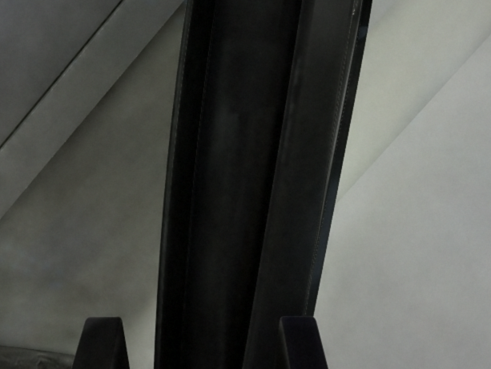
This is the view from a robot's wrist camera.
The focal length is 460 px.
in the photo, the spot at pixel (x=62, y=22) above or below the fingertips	Above.
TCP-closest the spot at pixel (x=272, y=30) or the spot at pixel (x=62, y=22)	The spot at pixel (x=272, y=30).
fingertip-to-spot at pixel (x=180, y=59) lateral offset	7 mm left.
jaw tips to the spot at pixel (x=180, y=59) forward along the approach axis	89 mm.
